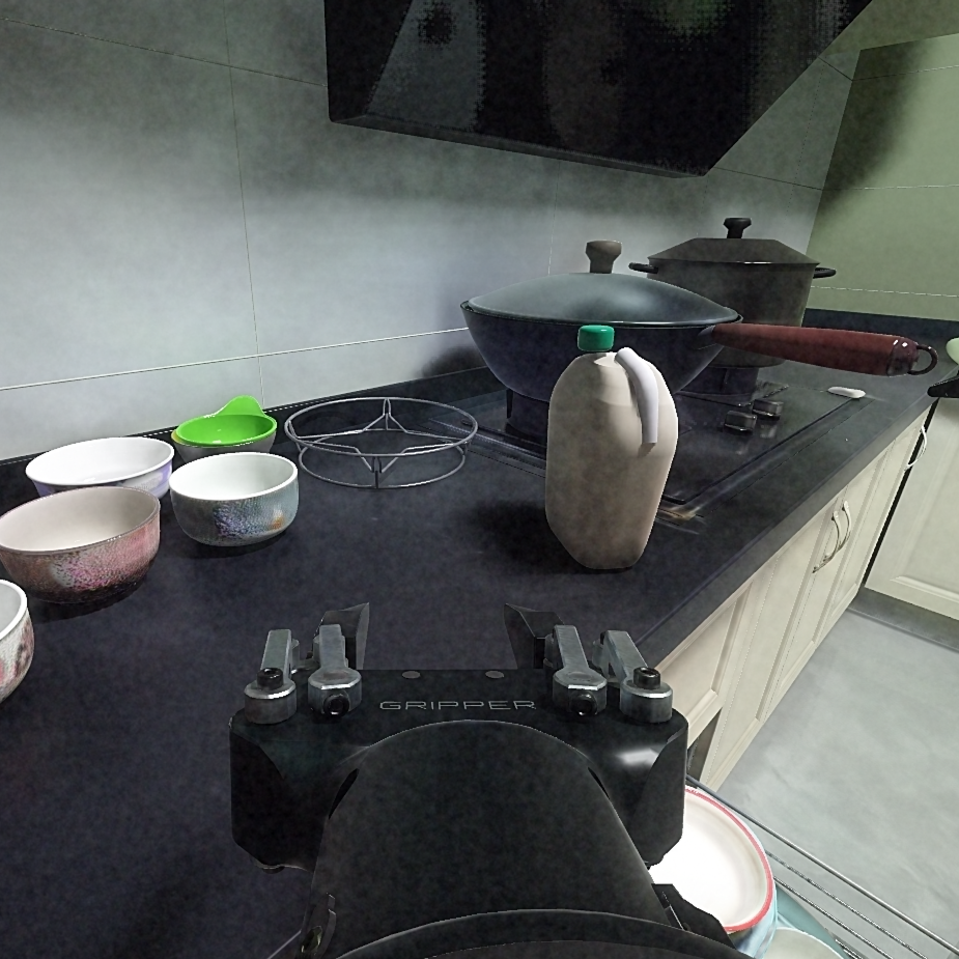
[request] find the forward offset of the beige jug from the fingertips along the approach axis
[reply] 8.3 inches.
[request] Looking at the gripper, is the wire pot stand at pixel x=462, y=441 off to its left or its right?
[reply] Right.
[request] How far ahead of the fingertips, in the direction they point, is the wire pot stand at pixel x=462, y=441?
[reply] 17.0 inches.
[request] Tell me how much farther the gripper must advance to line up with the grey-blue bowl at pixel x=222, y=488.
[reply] 13.8 inches.
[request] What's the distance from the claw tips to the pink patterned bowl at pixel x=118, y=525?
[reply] 14.7 inches.
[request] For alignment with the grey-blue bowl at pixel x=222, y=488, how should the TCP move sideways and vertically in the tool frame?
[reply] Left 7.9 inches, up 0.8 inches.
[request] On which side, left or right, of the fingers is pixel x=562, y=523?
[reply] Right.
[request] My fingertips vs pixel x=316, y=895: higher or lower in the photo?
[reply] Higher.
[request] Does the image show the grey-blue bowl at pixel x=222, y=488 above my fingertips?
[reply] Yes.
